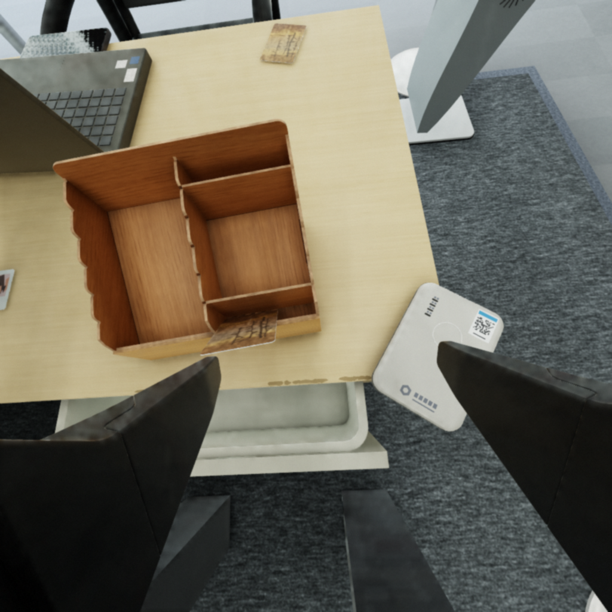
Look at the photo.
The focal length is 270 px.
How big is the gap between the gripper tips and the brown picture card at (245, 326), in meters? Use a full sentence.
Distance from the claw tips to the brown picture card at (245, 326) is estimated at 0.144 m.
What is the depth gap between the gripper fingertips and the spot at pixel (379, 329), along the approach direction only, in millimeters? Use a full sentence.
The forward distance from the fingertips along the gripper's axis to the spot at pixel (379, 329) is 169 mm.
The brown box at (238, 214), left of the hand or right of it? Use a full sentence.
Measured against the claw, the brown box at (238, 214) lies left.
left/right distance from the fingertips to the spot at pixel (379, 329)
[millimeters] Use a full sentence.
Lining my fingers up with the spot at pixel (379, 329) takes a sideways move of 75 mm to the right.
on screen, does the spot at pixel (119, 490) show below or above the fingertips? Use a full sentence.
In the camera image, the spot at pixel (119, 490) is below the fingertips.
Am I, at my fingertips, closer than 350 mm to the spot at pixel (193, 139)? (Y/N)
Y
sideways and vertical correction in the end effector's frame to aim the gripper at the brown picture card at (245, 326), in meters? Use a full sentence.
To center the brown picture card at (245, 326) on the tool axis, the gripper moves 0.058 m to the left and 0.035 m down.
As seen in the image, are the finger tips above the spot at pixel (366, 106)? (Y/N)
N.
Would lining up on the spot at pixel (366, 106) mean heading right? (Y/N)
Y
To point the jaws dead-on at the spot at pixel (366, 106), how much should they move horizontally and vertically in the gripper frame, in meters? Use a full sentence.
The in-plane displacement from the gripper axis to the spot at pixel (366, 106) amounts to 0.089 m to the right and 0.204 m up.
